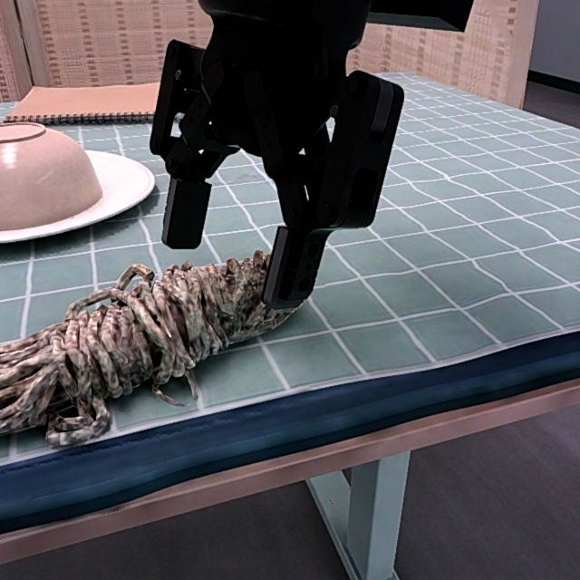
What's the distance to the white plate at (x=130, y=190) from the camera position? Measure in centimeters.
around 46 centimetres
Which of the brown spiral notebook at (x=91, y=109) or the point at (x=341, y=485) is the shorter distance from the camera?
the brown spiral notebook at (x=91, y=109)
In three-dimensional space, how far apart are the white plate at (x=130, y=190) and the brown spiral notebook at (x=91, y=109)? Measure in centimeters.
around 30 centimetres
